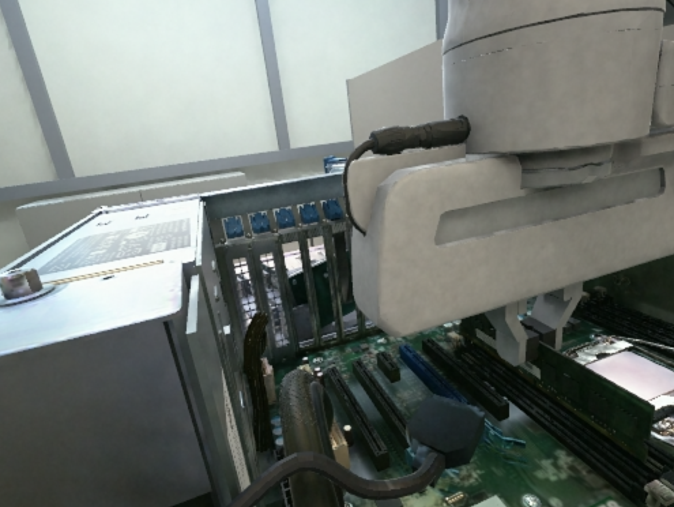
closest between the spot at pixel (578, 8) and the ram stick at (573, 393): The spot at pixel (578, 8)
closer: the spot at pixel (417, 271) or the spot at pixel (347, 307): The spot at pixel (417, 271)
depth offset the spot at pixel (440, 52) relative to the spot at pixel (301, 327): 144 cm
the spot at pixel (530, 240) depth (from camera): 18 cm
